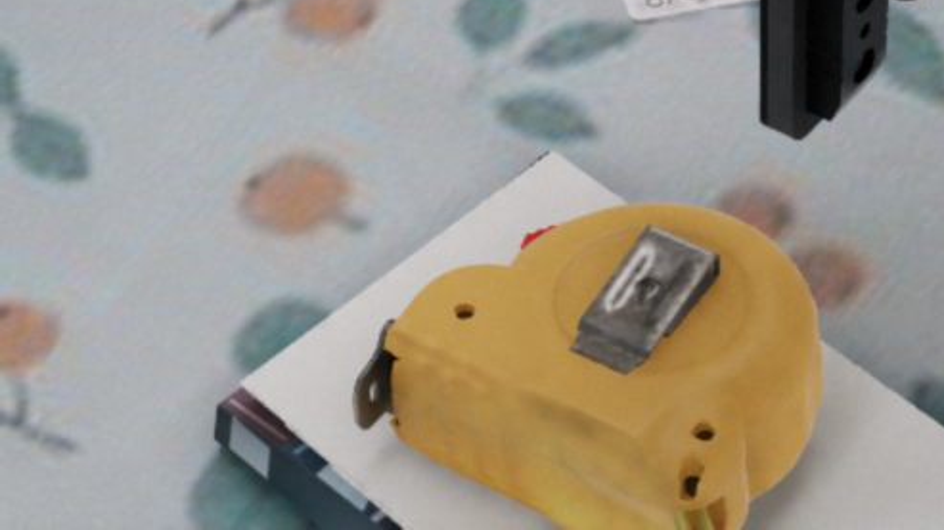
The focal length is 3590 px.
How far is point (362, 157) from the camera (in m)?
0.805
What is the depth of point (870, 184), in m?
0.794
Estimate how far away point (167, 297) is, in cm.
77.7
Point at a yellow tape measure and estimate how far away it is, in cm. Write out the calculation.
Position in the image: (682, 419)
Opposite edges: (446, 273), (804, 449)
Size in the image = √((804 − 446)² + (449 − 273)²) = 399 px
True size ≈ 7.8 cm
Distance = focal length × true size / size in the image = 3590 × 7.8 / 399 = 70.2 cm
